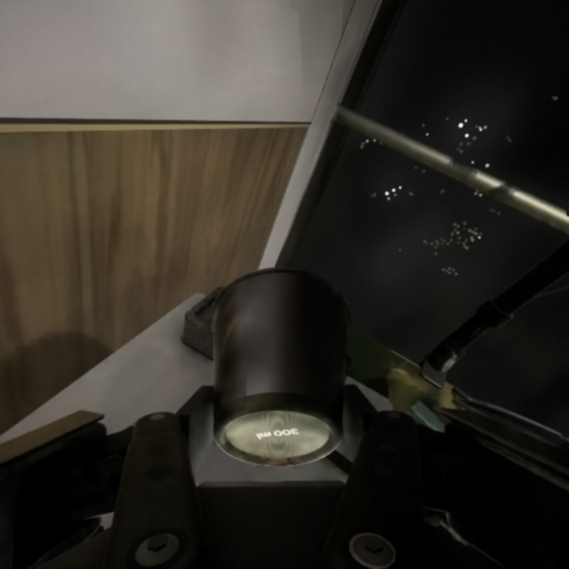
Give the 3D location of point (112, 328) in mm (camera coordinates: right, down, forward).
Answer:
(-264, 68, 476)

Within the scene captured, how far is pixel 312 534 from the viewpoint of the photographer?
4.7 centimetres

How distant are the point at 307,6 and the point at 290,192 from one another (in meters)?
0.369

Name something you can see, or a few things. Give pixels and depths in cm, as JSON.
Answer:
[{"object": "dark cup", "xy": [259, 316], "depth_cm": 12.5}]

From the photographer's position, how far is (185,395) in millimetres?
212

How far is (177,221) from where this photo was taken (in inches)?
18.30

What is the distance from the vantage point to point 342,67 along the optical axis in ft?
2.080

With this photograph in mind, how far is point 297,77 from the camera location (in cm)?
51.8

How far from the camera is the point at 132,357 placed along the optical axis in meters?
0.222

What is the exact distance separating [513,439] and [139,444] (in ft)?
0.271

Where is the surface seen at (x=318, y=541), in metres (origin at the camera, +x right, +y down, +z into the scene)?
(0.005, 0.038, 0.046)

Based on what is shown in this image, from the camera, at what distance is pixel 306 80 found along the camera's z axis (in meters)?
0.546

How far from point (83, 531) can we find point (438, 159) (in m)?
0.818

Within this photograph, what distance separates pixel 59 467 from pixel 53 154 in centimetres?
29.0

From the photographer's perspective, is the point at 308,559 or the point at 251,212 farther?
the point at 251,212

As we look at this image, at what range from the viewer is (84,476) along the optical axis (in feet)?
0.254

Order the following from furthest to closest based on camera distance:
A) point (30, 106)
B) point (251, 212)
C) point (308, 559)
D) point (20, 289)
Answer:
point (251, 212)
point (20, 289)
point (30, 106)
point (308, 559)

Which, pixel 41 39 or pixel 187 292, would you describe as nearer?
pixel 41 39
